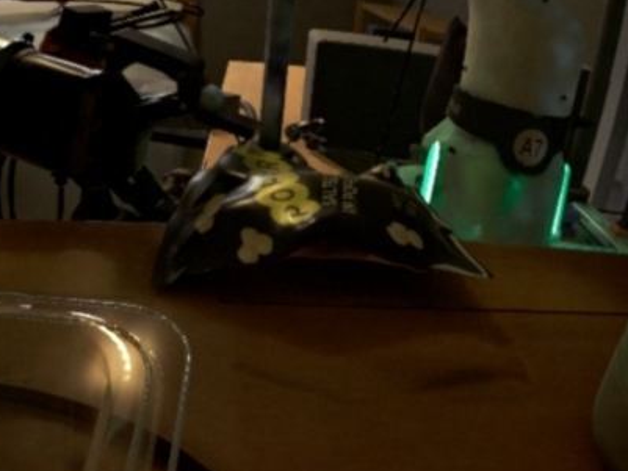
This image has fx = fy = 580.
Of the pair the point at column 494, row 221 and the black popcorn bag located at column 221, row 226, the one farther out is the point at column 494, row 221.
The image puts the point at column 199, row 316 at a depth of 26 centimetres.
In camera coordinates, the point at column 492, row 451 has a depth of 21 centimetres.
